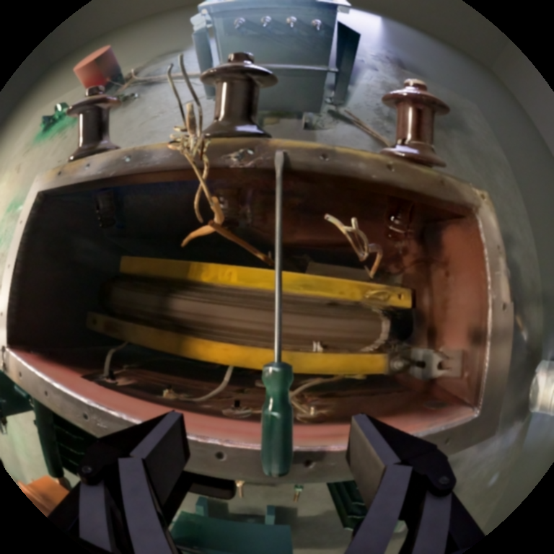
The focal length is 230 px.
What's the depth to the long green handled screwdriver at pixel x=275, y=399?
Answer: 192 millimetres.
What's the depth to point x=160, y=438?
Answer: 61 millimetres.
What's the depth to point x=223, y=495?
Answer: 773 millimetres.
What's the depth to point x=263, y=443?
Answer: 182 millimetres.
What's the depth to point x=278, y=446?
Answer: 176 millimetres.
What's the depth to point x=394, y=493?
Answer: 35 millimetres.
